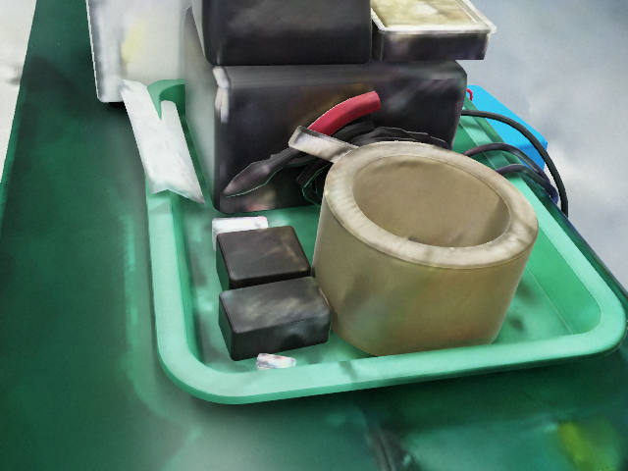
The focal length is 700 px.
1. Farther one, the red handled cutters at 351,111 or the beige hollow cylinder at 452,255?
the red handled cutters
2. Depth estimate for the black cord at 547,158, please. (Unit: centimetres)
~42.5 centimeters
3. How far does the small black block at 306,310 lie from the point of view of this shot? (Unit: centimetres)
~31.2 centimeters
4. By what amount is the spot at pixel 85,28 deeper than the flat silver-white bar at 323,147? (Unit: centimetres)
~23.2 centimeters
5. So how far away from us is the white notched strip at 176,175 in this picture? (Unit: centimetres)
~38.2 centimeters
6. What is the distance between the camera and the spot at pixel 347,220? (Unit: centimetres)
~29.7 centimeters
